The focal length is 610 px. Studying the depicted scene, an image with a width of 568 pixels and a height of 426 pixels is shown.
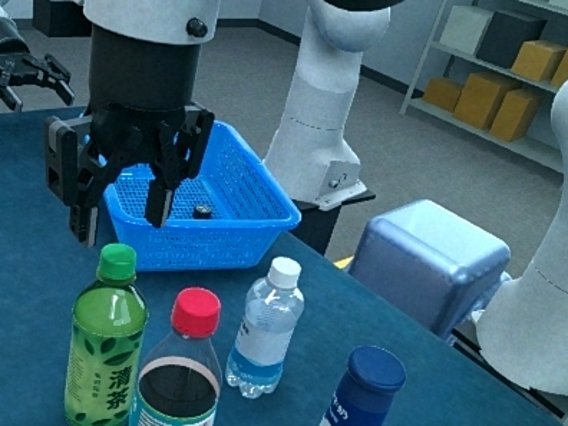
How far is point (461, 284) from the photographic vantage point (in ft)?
3.336

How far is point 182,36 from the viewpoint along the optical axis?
37.9 centimetres

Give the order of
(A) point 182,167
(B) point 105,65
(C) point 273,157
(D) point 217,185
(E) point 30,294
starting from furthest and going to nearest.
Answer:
(C) point 273,157 > (D) point 217,185 > (E) point 30,294 > (A) point 182,167 > (B) point 105,65

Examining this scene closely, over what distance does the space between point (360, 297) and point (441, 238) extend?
25.8 centimetres

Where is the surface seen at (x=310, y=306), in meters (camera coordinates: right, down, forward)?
(0.036, 0.130, 0.850)

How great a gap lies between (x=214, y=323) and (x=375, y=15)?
2.094 feet

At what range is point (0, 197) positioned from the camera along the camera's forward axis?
881mm

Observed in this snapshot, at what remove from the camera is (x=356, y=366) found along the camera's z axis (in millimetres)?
497

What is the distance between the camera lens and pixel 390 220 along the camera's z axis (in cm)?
110.3

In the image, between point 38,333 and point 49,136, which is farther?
point 38,333

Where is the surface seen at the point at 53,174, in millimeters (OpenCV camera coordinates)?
(-164, -28, 420)

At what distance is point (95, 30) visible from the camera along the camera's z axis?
0.390m

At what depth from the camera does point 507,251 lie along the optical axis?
1.131 metres

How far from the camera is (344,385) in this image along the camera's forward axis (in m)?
0.509

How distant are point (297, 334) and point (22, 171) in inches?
20.85

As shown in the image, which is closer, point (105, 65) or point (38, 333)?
point (105, 65)

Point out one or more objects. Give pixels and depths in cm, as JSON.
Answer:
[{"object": "clear water bottle", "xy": [261, 359], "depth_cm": 63.8}, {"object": "dark drink bottle", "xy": [167, 382], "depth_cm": 41.0}, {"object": "green bottle", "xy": [112, 319], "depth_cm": 49.8}]

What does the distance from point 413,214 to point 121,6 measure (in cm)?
86.3
